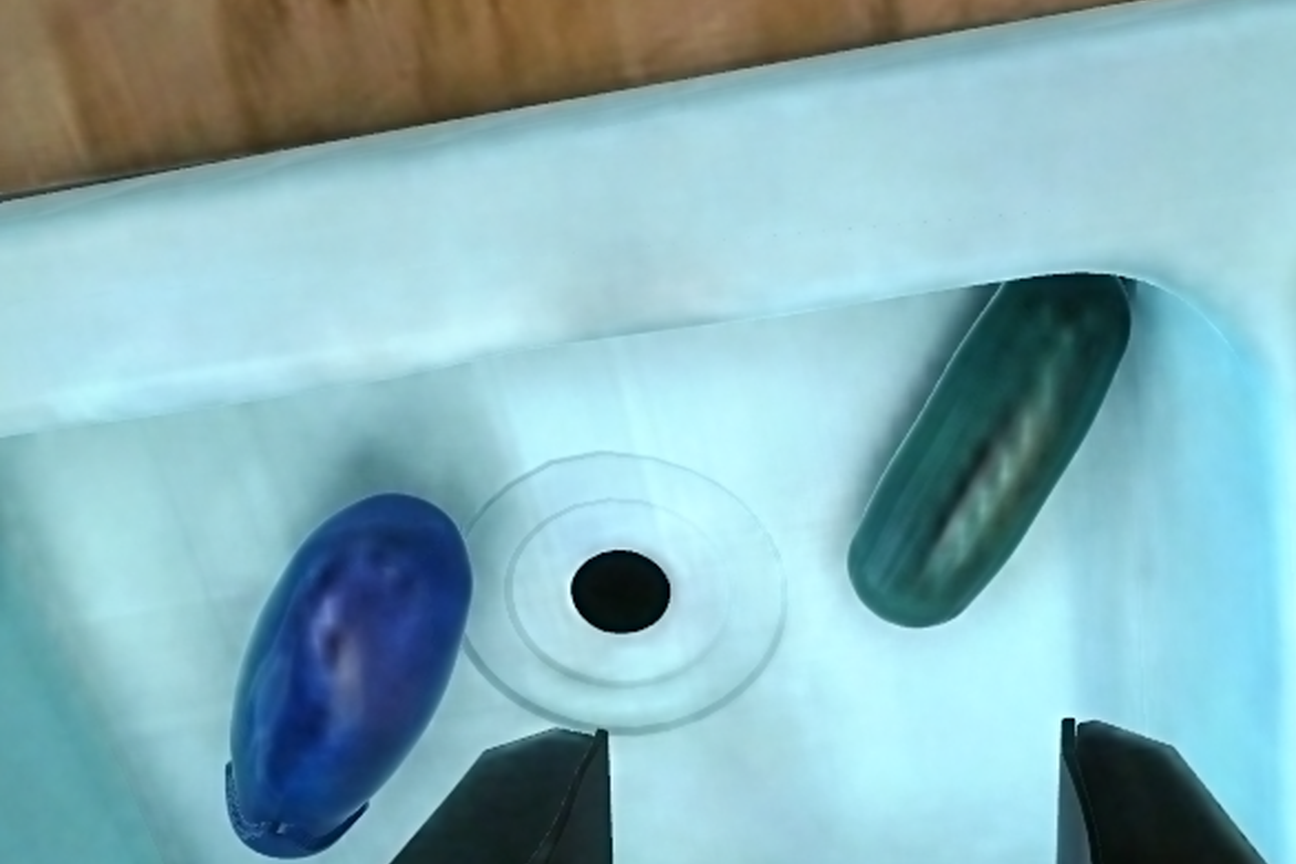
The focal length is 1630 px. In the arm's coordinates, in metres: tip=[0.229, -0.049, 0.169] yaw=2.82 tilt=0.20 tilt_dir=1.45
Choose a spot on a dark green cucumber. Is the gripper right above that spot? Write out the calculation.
Dark green cucumber: at (914, 522)
Spot straight below the gripper: (812, 410)
Offset right in the image ≈ 0.015 m
Offset up in the image ≈ -0.008 m
Image right, in the arm's axes = (cos(yaw), sin(yaw)) = (cos(2.82), sin(2.82)) = (-0.949, 0.316)
Image up, in the arm's axes = (-sin(yaw), cos(yaw)) = (-0.316, -0.949)
Move = offset right × image right + offset up × image up = 0.015 × (-0.949, 0.316) + (-0.008) × (-0.316, -0.949) = (-0.012, 0.012) m
Goal = tip + move = (0.229, -0.049) + (-0.012, 0.012) = (0.217, -0.037) m
Distance to move = √((-0.012)² + 0.012²) = 0.017 m
Lined up (within 0.02 m)? 0.017 < 0.02, so yes
